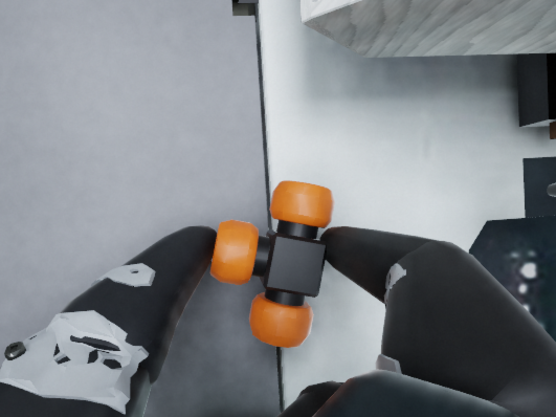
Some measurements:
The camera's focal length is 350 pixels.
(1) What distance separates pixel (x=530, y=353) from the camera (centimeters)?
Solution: 3.6 cm
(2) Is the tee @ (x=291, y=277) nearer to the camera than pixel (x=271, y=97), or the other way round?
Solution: the tee @ (x=291, y=277)
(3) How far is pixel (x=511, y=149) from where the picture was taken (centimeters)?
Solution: 14.0 cm
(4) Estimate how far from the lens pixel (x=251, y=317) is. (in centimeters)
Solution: 9.9 cm
